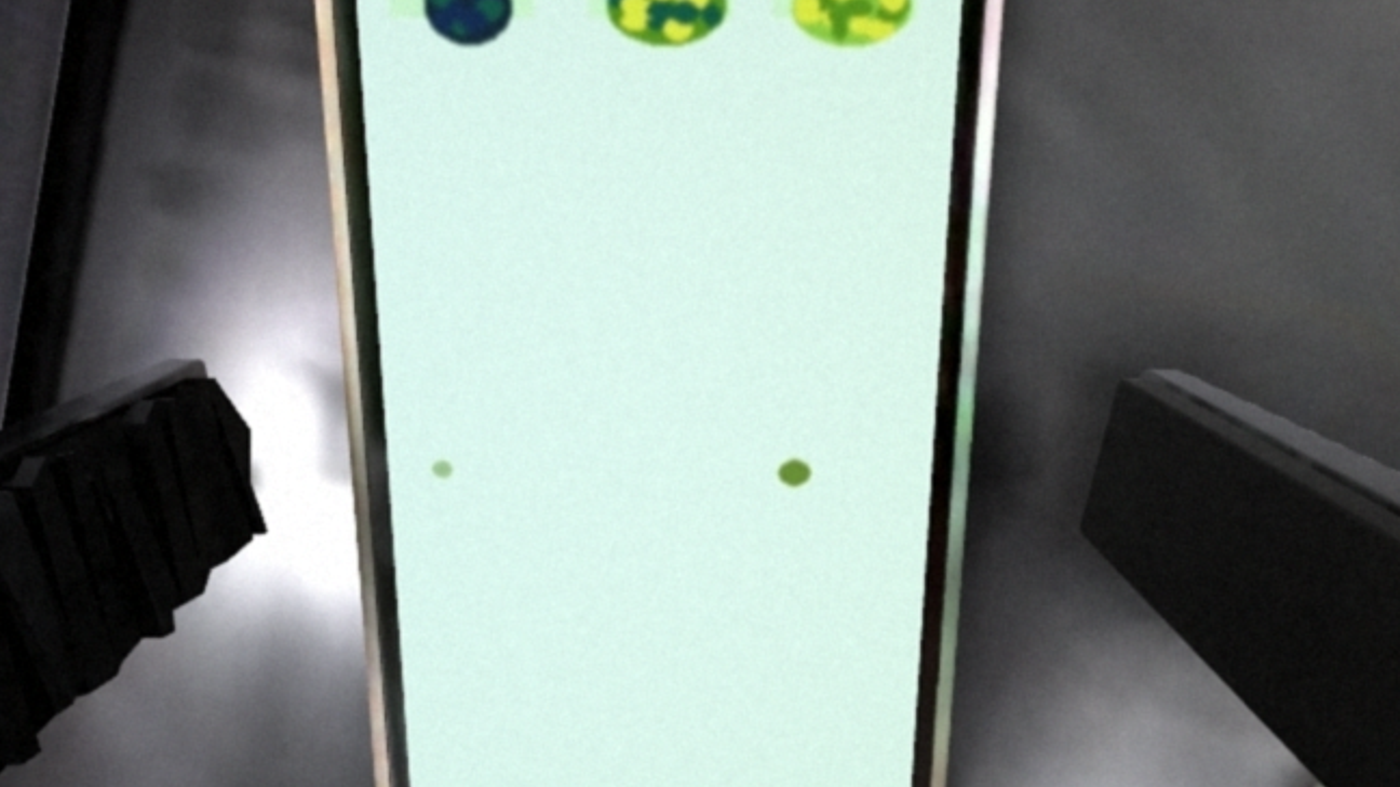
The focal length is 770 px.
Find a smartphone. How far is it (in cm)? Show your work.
Location: (727, 509)
Opposite edges: (350, 457), (970, 457)
Span in pixels = 970 - 350 = 620 px
Physical span ~ 7.5 cm
Distance from the camera = focal length * physical span / span in pixels = 770 * 7.5 / 620 = 9.3 cm
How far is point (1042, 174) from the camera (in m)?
0.10
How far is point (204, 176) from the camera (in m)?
0.10
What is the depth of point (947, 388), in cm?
9.2
